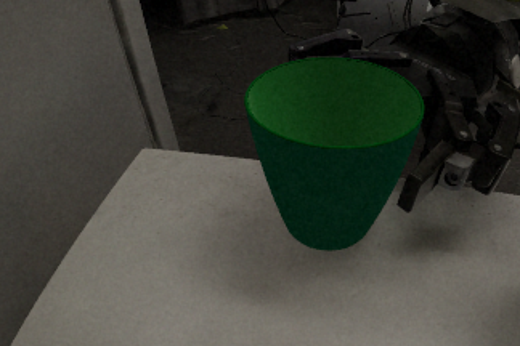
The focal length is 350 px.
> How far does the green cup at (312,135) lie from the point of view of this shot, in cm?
19.8 cm.
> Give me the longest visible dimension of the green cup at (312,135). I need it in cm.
9.1 cm.
